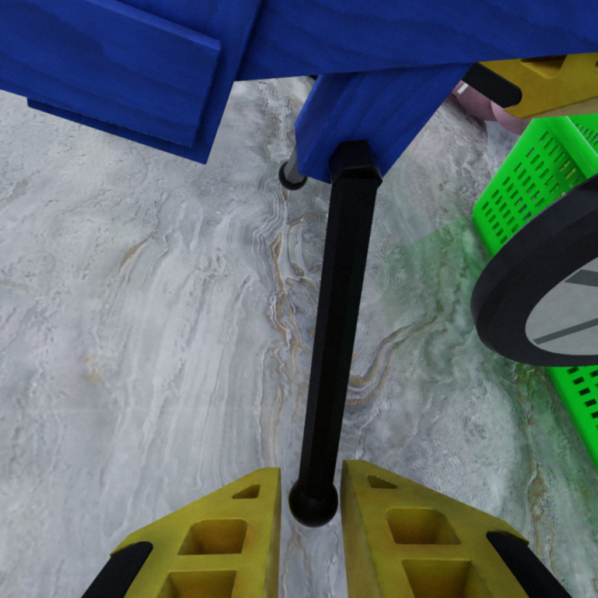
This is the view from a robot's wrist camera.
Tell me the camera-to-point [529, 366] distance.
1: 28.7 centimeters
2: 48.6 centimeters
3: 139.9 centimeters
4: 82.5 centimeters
1
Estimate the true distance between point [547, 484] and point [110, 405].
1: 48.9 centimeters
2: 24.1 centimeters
2
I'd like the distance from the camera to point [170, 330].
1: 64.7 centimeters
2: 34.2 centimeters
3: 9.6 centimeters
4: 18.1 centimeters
4
